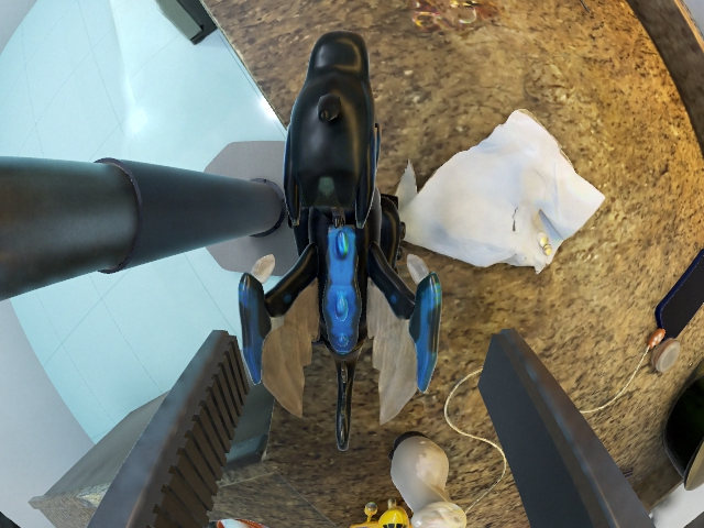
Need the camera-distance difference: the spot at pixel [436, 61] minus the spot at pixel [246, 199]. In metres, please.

-0.524 metres

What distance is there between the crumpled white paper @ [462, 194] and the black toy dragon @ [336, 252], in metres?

0.147 metres

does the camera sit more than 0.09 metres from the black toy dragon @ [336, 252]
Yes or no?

yes

